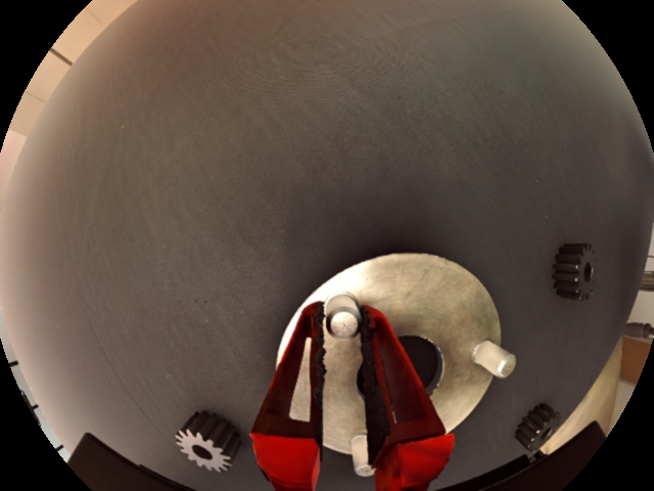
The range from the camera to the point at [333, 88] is 12cm.
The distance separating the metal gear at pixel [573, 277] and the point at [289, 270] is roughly 19cm.
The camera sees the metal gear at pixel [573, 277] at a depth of 9cm.
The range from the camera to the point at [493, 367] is 9cm.
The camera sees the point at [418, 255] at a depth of 11cm.
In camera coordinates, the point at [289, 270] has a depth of 12cm.
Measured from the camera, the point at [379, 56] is 12cm away.
